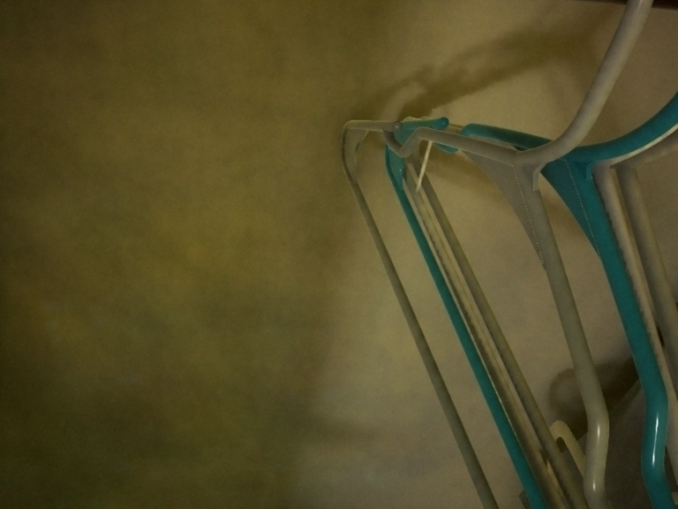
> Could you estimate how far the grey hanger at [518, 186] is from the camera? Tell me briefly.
Somewhere near 21 centimeters.
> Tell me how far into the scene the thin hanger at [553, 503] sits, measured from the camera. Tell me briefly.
25 centimeters or so.
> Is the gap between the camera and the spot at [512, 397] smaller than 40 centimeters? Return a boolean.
True
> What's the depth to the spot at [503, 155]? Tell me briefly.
22 centimeters.
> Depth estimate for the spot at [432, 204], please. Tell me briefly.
Depth: 40 centimeters.
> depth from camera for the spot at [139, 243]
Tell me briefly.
55 centimeters.
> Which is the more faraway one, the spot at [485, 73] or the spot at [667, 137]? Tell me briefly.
The spot at [485, 73] lies farther out.
